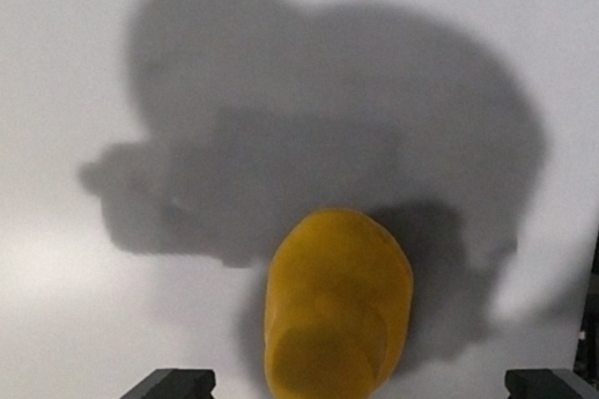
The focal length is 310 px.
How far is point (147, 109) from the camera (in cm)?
17.4
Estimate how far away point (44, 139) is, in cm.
18.0
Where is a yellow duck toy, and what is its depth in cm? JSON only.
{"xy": [334, 339], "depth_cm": 10.2}
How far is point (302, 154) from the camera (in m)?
0.17
